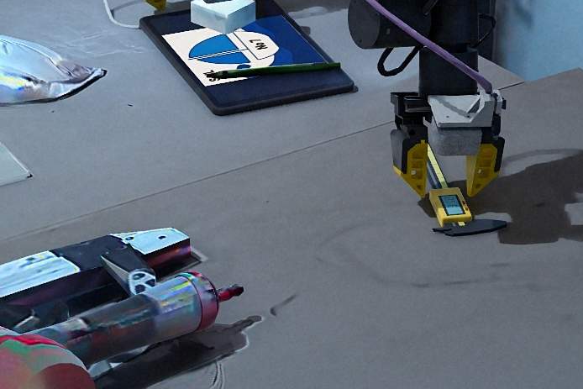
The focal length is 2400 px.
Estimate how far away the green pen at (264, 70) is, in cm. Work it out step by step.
Actual span ~ 14.8 cm
Opposite edges: (205, 76), (341, 64)
Apparent span = sqrt((341 - 205)**2 + (76 - 64)**2) = 137 px
Depth = focal length * actual span / apparent span = 2400 * 14.8 / 137 = 259.3 cm
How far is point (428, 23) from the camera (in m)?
2.262
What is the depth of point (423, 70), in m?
2.303
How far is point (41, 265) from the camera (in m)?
2.170
